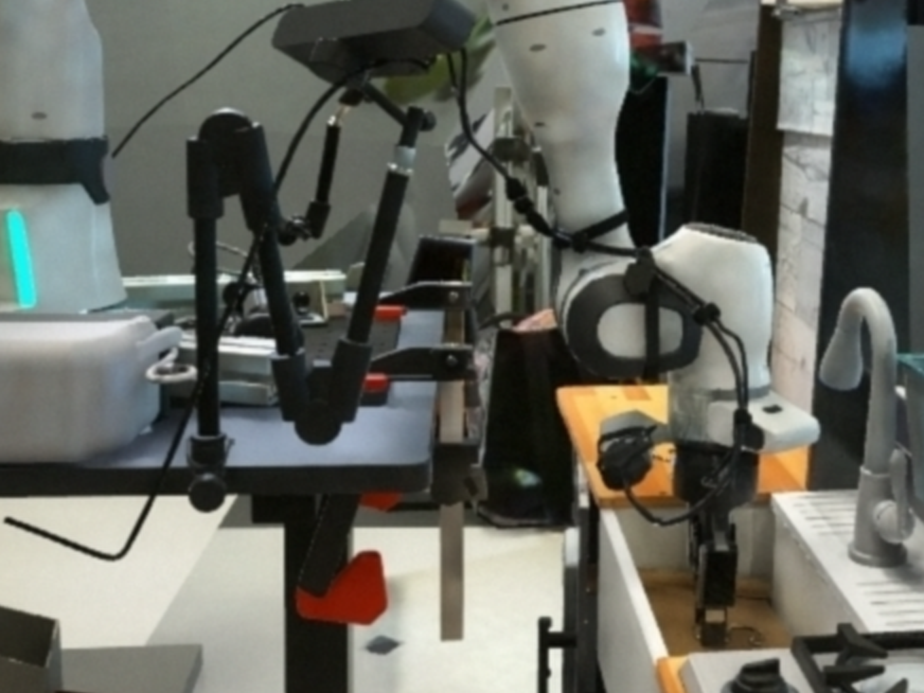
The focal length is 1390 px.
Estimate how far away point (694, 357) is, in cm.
113.7
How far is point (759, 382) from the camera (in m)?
1.160
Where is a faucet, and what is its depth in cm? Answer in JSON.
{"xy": [884, 556], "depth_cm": 113.6}
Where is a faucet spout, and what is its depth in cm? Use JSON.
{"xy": [880, 424], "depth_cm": 112.9}
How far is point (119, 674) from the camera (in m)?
2.061
